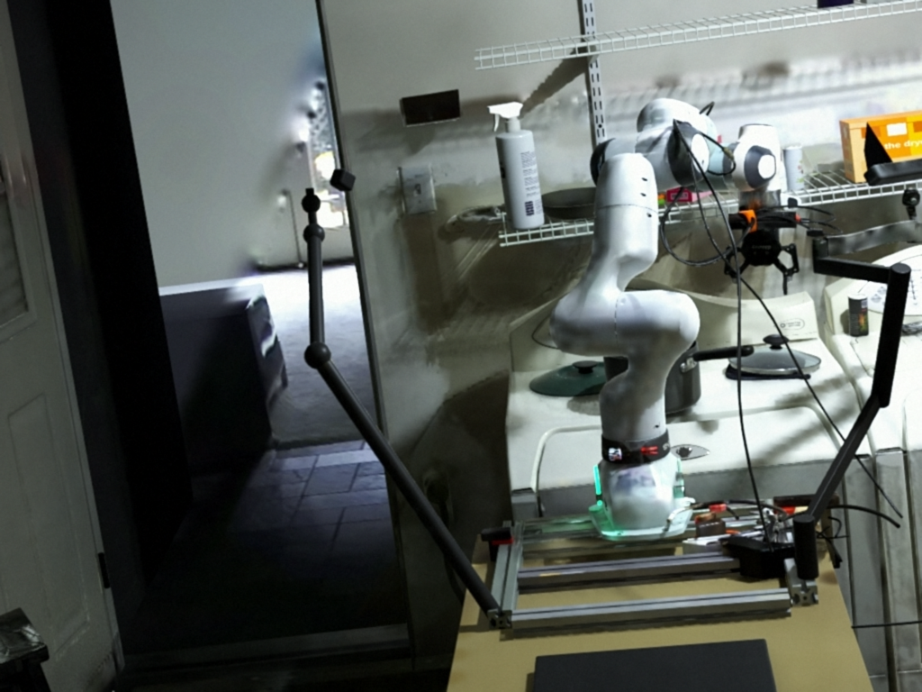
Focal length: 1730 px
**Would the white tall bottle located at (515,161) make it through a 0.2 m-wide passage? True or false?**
true

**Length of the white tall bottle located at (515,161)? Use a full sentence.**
Physically, the white tall bottle located at (515,161) is about 0.21 m in length.

